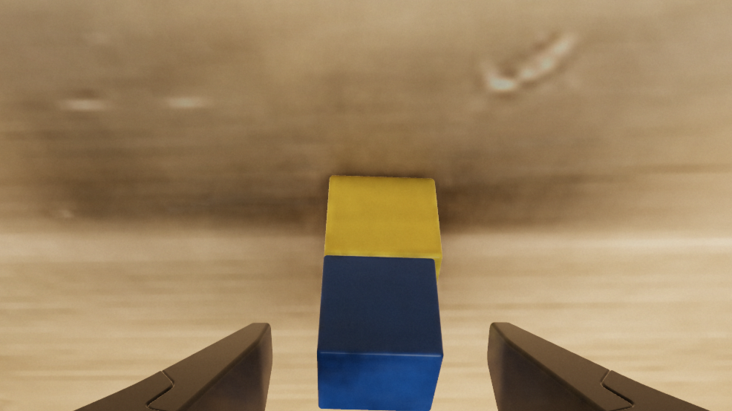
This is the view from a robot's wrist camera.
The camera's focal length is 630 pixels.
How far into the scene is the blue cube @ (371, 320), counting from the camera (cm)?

13.1 centimetres from the camera.

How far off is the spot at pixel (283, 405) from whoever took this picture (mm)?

The spot at pixel (283, 405) sits about 250 millimetres away.

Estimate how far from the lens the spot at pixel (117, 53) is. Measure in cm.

Approximately 13.8 centimetres.

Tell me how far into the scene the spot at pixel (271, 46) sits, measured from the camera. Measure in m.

Its depth is about 0.137 metres.

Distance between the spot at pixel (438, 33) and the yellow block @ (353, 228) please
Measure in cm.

Somewhere around 4.8 centimetres.

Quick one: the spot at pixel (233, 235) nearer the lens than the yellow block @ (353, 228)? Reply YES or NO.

NO

